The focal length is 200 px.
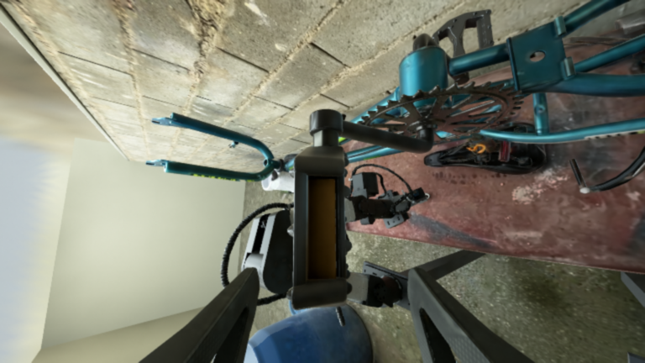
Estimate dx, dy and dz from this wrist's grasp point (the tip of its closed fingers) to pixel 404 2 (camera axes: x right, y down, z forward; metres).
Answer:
(0.189, -0.468, 0.380)

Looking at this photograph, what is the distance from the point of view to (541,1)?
0.469 m

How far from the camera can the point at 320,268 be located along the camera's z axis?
9.6cm

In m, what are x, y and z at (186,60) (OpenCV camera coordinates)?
(-0.478, -0.424, 0.709)

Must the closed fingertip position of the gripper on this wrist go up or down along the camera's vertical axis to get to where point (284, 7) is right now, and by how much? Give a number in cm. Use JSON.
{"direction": "up", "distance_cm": 47.5}

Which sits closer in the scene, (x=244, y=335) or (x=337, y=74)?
(x=244, y=335)

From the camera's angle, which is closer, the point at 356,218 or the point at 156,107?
the point at 356,218

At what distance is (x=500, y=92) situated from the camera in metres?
0.176

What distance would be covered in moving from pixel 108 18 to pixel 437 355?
94.0 cm

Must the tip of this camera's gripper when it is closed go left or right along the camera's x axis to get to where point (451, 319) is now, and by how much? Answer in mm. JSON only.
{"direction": "right", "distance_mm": 35}

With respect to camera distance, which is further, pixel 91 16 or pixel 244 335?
pixel 91 16

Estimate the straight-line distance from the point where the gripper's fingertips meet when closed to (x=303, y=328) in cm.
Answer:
167.2

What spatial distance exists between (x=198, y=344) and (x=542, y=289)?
1478 mm

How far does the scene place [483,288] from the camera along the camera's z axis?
44.13 inches

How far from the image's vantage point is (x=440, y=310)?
0.068 metres

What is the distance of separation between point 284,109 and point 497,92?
0.987m

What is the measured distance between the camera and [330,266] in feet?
0.314

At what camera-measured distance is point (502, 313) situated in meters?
1.051

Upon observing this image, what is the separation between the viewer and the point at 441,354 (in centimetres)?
7.5

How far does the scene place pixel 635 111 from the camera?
40.5cm

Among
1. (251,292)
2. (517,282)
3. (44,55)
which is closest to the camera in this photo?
(251,292)

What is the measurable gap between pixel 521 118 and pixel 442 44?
0.999 feet

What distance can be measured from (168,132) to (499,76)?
196.5cm

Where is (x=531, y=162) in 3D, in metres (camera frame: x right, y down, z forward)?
(0.499, -0.045, 0.482)

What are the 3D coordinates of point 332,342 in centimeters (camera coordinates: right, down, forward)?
(7.4, 113.0, 141.5)

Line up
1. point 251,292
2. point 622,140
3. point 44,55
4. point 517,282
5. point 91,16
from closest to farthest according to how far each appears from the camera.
point 251,292, point 622,140, point 91,16, point 44,55, point 517,282

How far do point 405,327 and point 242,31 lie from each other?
1882 millimetres
